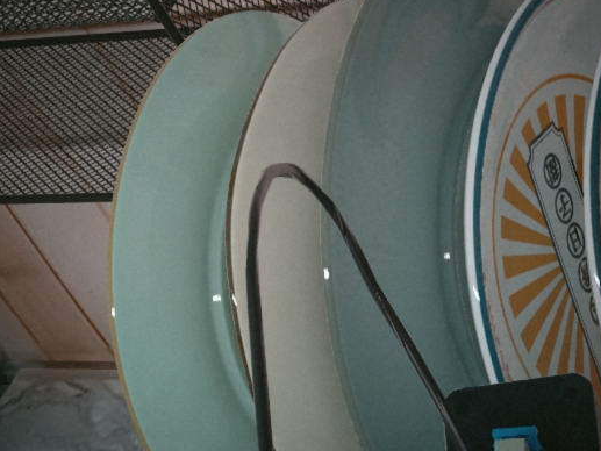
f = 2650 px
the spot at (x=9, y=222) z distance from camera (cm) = 149.5
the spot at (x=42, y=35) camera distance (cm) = 135.8
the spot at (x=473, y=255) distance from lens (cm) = 83.0
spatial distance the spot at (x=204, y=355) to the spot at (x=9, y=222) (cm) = 59.2
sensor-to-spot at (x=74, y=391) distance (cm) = 151.7
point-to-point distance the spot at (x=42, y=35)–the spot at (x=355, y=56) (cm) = 53.0
